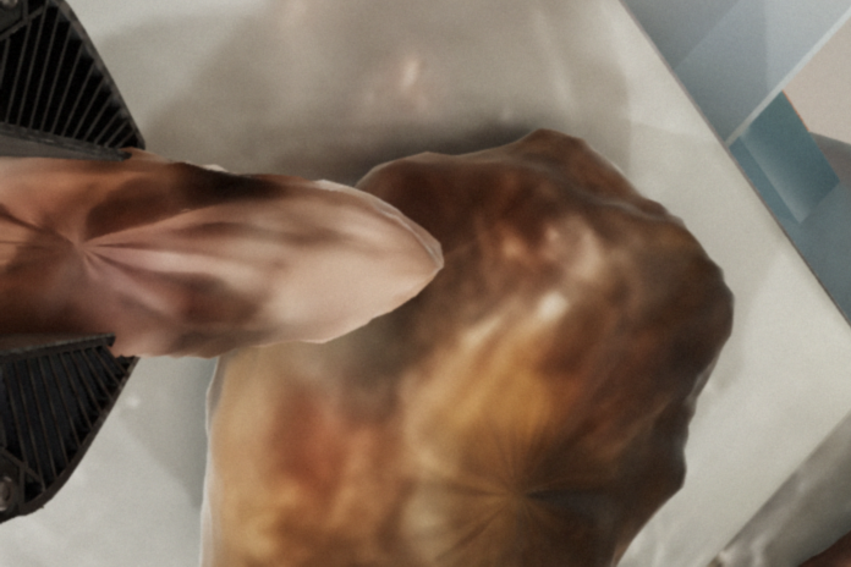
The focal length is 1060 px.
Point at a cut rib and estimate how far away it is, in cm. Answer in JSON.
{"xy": [157, 258], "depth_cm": 18.7}
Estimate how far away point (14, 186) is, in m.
0.176
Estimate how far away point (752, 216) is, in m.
0.350
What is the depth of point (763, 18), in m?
0.429
